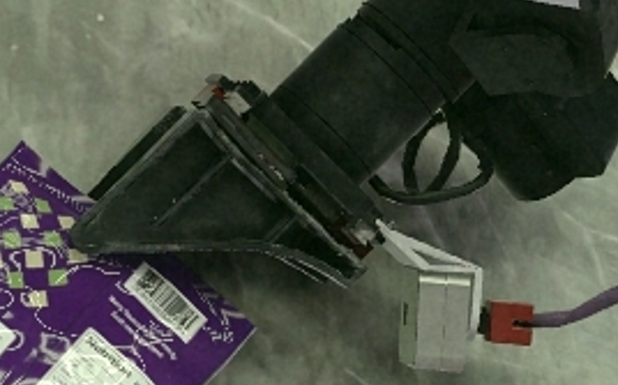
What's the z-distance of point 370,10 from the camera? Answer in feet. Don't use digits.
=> Six feet.
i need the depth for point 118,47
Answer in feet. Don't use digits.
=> Seven feet.
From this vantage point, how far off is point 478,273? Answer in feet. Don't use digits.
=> Six feet.
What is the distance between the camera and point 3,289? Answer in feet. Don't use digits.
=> Six feet.
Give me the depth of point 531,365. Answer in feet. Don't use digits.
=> Seven feet.
